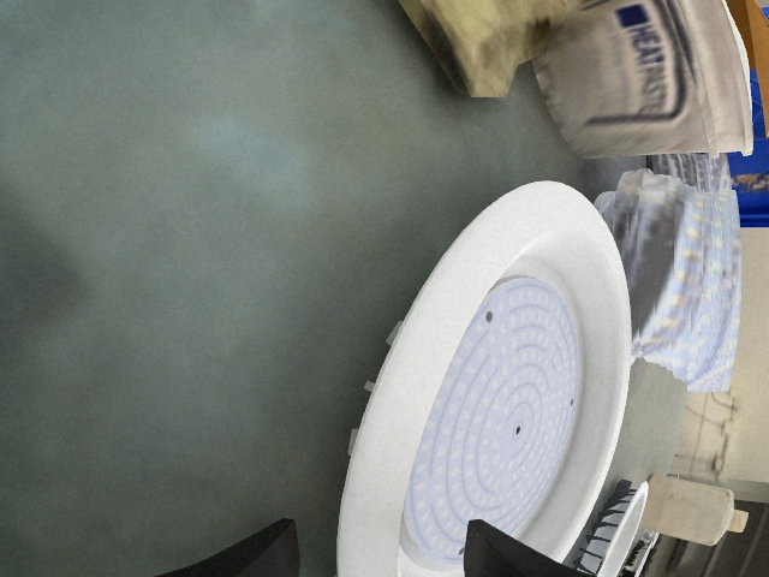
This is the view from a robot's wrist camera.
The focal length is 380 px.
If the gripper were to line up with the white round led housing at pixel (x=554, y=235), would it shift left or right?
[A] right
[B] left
A
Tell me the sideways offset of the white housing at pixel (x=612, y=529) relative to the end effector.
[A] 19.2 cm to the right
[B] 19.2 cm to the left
A
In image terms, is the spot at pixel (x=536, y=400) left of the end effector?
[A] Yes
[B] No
B
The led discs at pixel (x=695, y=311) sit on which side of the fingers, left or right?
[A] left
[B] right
B
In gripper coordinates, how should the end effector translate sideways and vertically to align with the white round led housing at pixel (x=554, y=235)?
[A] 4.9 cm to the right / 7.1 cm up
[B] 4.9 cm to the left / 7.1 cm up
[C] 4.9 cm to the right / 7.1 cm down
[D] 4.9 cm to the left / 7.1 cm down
A
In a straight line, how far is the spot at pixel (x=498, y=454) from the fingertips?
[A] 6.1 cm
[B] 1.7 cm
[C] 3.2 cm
A
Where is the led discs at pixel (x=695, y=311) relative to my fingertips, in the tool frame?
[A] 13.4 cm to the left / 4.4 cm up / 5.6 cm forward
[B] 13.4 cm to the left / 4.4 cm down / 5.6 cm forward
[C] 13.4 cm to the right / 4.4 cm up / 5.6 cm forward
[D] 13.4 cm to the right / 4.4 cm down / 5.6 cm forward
C
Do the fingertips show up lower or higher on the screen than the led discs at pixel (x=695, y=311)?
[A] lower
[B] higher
A
